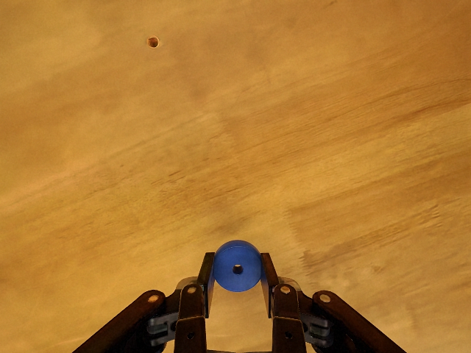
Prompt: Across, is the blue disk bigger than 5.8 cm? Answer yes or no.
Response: no

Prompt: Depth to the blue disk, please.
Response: 14 cm

